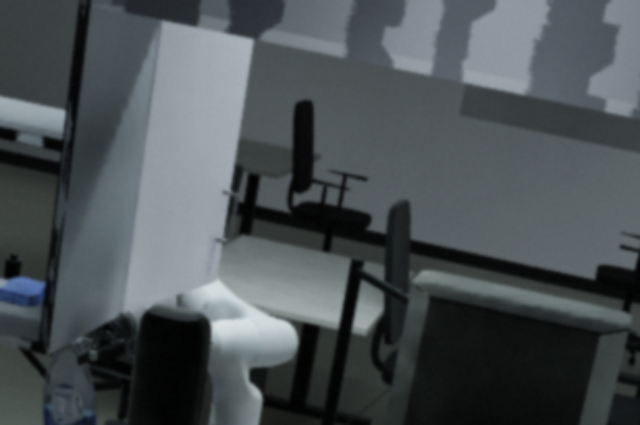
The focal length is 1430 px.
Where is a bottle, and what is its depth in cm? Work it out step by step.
Pixel: (65, 401)
Endpoints: (42, 393), (95, 393)
Apparent size = 95 - 42 = 53 px
Actual size ≈ 10.4 cm
Depth = focal length · actual size / apparent size = 1430 · 10.4 / 53 = 280.6 cm
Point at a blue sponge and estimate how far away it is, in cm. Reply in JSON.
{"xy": [18, 285], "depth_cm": 244.3}
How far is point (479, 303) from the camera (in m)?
2.115
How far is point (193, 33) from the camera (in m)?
2.527
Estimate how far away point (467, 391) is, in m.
2.334
